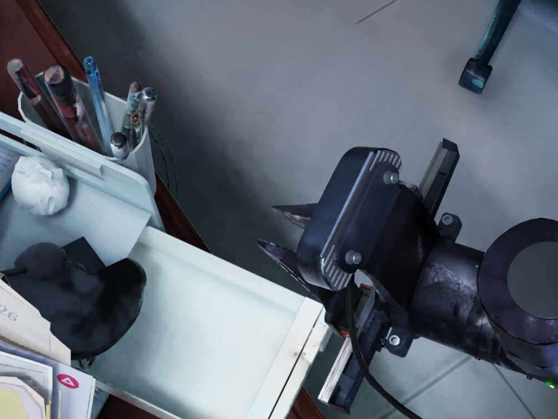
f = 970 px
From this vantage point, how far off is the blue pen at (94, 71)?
0.6m

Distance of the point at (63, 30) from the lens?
1.8m

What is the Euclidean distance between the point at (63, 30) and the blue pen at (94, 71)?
1.2m

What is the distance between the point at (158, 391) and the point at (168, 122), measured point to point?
1.1m

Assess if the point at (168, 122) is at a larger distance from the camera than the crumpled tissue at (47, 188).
Yes

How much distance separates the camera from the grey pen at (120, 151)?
0.6m

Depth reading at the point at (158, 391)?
0.7m

